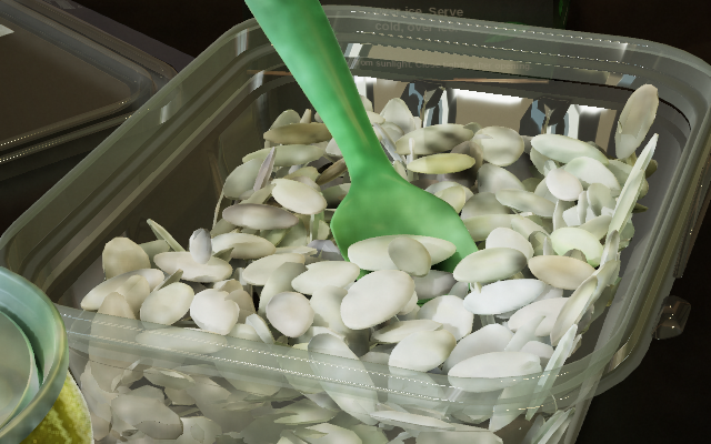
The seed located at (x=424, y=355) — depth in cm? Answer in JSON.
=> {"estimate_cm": 35.9}
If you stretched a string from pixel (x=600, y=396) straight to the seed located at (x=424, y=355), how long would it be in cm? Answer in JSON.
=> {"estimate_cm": 9.3}
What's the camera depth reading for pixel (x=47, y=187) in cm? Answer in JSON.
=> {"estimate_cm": 55.0}
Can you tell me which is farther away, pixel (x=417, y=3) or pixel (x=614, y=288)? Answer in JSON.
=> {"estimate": "pixel (x=417, y=3)"}
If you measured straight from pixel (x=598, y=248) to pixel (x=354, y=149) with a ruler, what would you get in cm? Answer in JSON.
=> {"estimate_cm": 6.8}
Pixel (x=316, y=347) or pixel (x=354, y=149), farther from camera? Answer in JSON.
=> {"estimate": "pixel (x=354, y=149)"}
